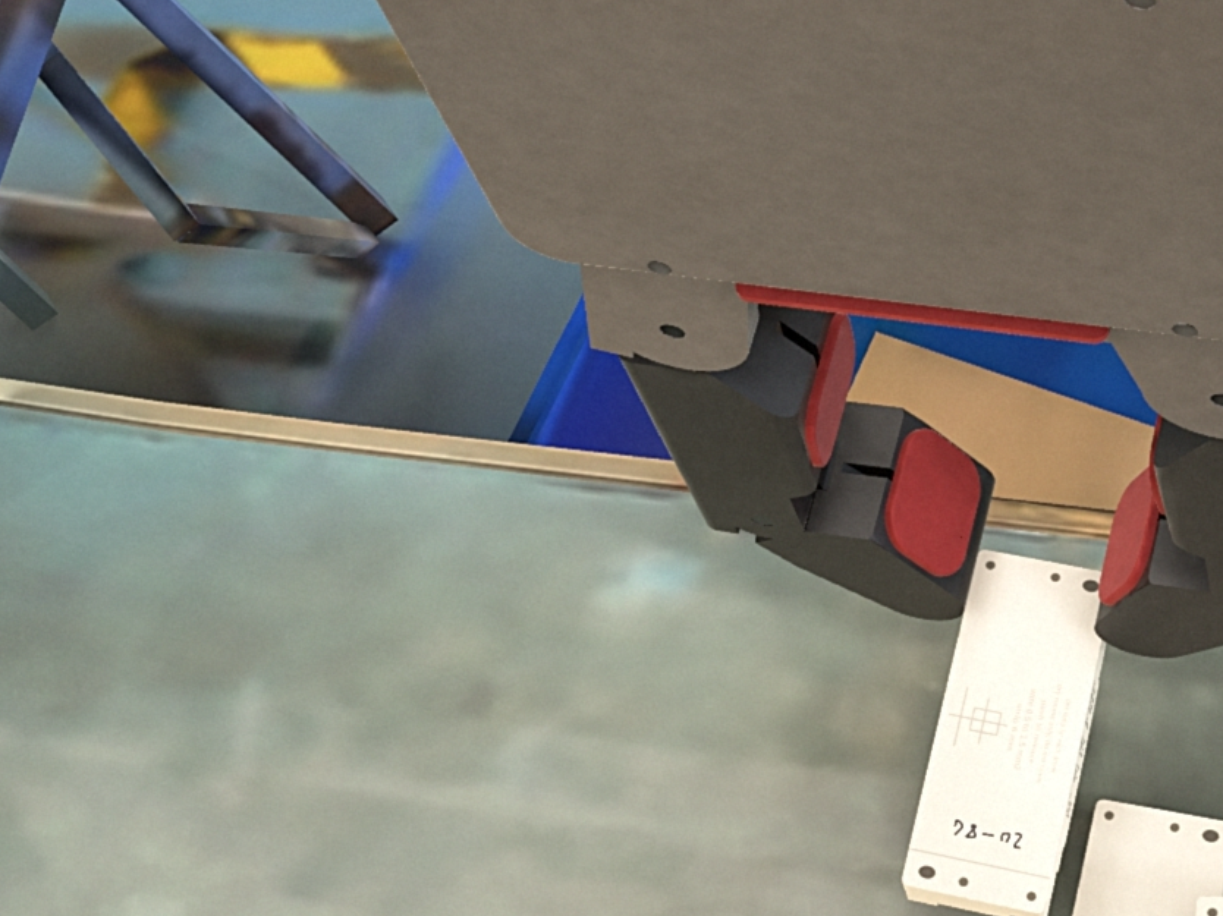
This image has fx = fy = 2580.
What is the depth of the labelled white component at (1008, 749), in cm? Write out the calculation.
Physical size ≈ 9.4 cm
Opposite edges: (972, 909), (1052, 563)
Size in the image = √((1052 - 972)² + (909 - 563)²) = 355 px
Distance = focal length × physical size / size in the image = 2580 × 9.4 / 355 = 68.3 cm
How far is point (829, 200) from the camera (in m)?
0.491
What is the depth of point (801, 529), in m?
0.645
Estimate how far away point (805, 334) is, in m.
0.599
